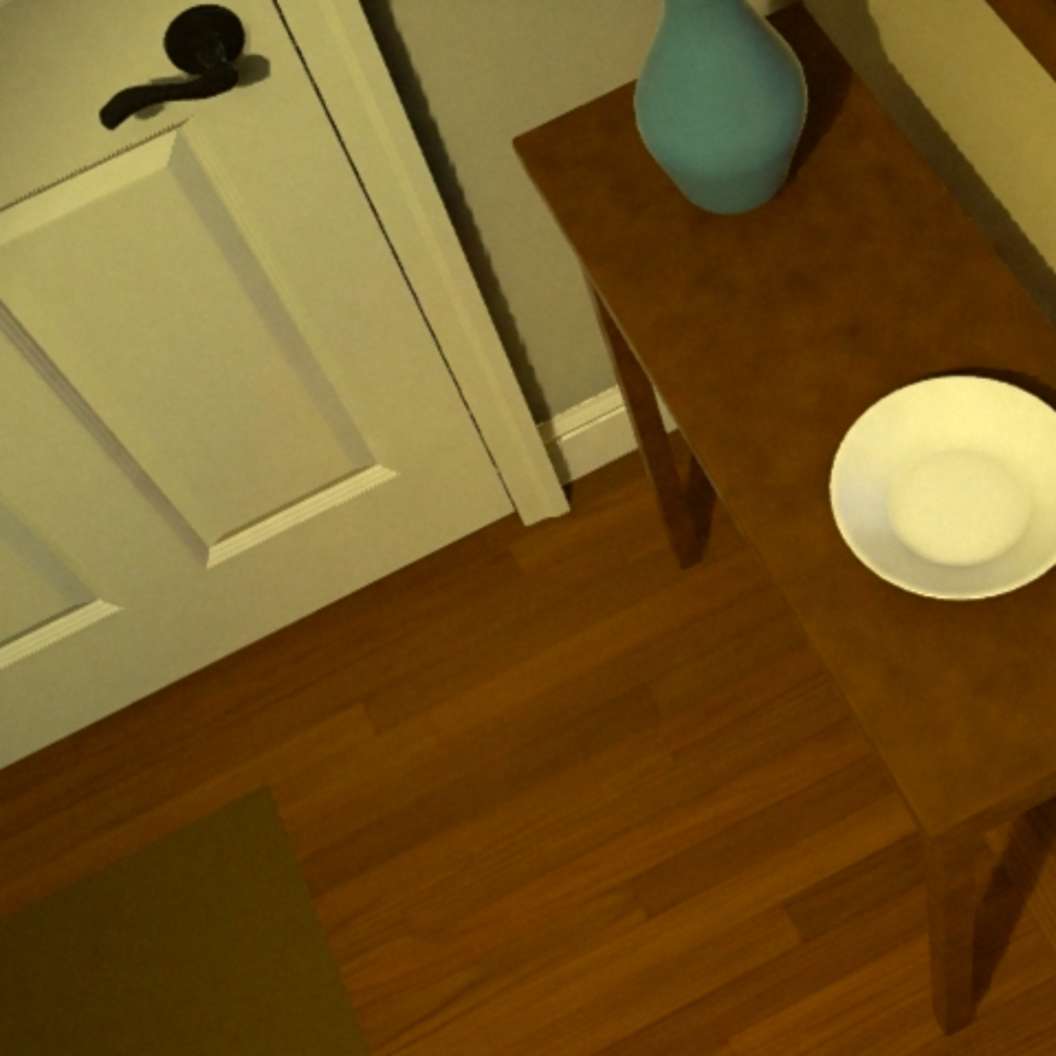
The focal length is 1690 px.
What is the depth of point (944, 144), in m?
1.485
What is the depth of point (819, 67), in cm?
141.8
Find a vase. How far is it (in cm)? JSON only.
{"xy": [744, 117], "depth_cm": 123.2}
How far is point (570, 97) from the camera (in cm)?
164.7
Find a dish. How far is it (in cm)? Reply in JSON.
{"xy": [947, 485], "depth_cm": 120.6}
